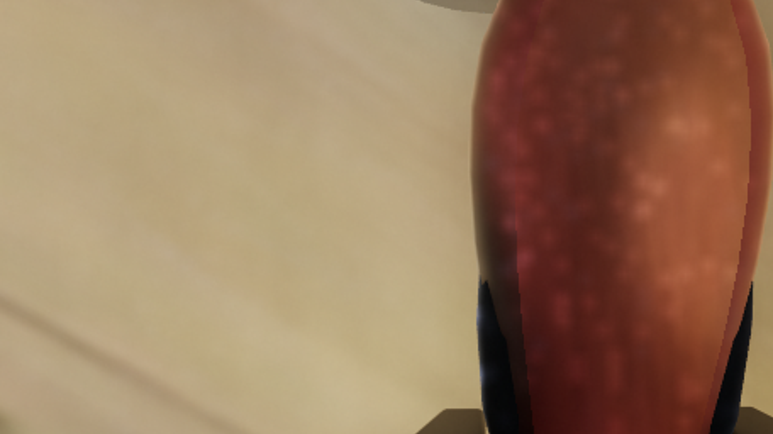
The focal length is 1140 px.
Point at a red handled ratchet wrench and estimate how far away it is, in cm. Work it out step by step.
Position in the image: (634, 277)
Edges: (476, 317), (752, 317)
Size in pixels = 752 − 476 = 276 px
Actual size ≈ 2.2 cm
Distance from the camera = focal length × actual size / size in pixels = 1140 × 2.2 / 276 = 9.1 cm
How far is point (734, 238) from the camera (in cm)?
8.4
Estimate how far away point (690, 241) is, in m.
0.082
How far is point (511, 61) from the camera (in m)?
0.083
